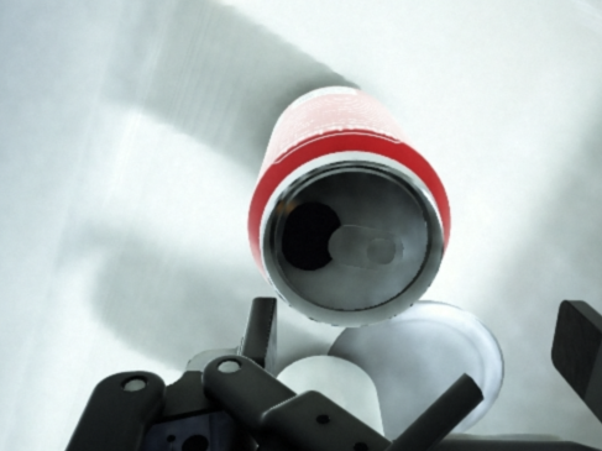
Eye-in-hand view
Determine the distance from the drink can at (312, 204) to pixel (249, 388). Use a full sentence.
The vector from the drink can at (312, 204) to pixel (249, 388) has a length of 6.5 centimeters.
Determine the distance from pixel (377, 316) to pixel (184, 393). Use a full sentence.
The vector from pixel (377, 316) to pixel (184, 393) has a length of 7.3 centimeters.
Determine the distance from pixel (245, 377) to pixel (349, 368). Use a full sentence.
The vector from pixel (245, 377) to pixel (349, 368) has a length of 20.4 centimeters.
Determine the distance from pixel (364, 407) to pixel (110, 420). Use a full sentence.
The vector from pixel (364, 407) to pixel (110, 420) has a length of 20.3 centimeters.
